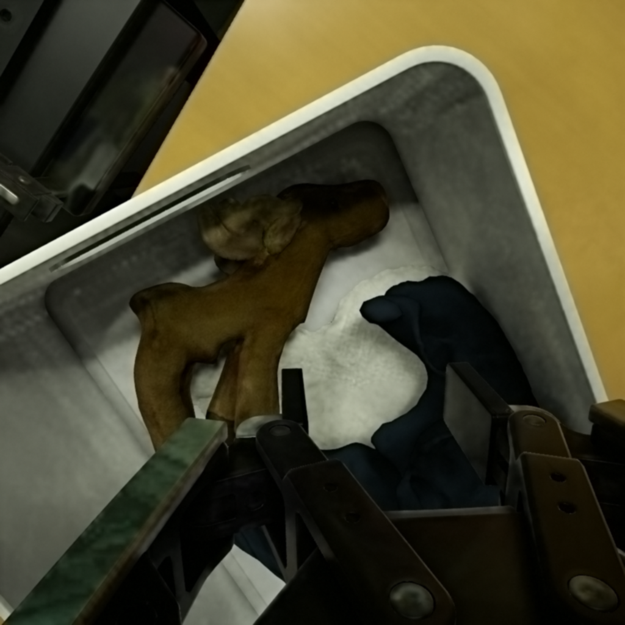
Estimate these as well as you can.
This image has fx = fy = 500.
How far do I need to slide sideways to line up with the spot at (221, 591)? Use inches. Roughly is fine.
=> Left 3 in.
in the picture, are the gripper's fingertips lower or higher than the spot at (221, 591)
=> Higher.
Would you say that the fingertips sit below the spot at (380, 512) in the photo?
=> No.
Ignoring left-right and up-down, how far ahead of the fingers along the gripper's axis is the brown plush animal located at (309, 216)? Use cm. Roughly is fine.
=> ~13 cm.
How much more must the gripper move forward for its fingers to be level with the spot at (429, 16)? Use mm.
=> ~190 mm.
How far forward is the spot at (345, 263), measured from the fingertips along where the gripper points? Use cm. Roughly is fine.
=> ~19 cm.
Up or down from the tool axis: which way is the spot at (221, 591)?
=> Down.
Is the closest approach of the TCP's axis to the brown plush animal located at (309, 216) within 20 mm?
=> No.
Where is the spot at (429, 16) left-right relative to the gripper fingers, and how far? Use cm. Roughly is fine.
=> Right 6 cm.
